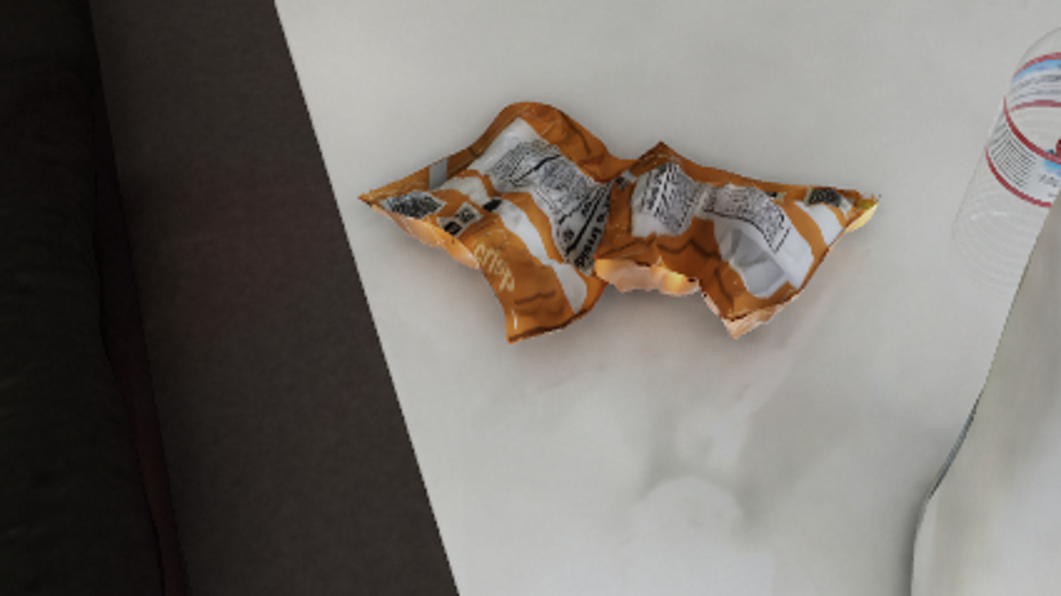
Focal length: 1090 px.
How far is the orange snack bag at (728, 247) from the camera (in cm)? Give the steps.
Actual size: about 11.4 cm
Endpoints: (607, 218), (816, 269)
Apparent size = sqrt((816 - 607)^2 + (269 - 218)^2) = 215 px
Distance = focal length * actual size / apparent size = 1090 * 11.4 / 215 = 57.8 cm
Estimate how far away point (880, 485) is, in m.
0.550
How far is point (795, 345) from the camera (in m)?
0.596
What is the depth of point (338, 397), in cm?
142.4
